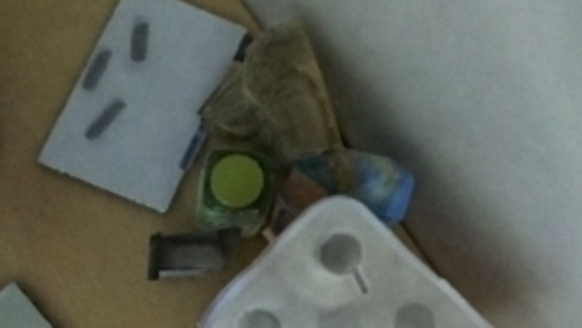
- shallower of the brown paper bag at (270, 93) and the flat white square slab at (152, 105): the brown paper bag
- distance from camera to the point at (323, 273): 30.2 inches
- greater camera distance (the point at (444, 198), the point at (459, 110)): the point at (444, 198)
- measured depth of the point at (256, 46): 37.2 inches
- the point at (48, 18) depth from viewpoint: 43.1 inches
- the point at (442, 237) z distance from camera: 38.3 inches
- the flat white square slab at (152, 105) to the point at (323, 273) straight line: 16.9 inches
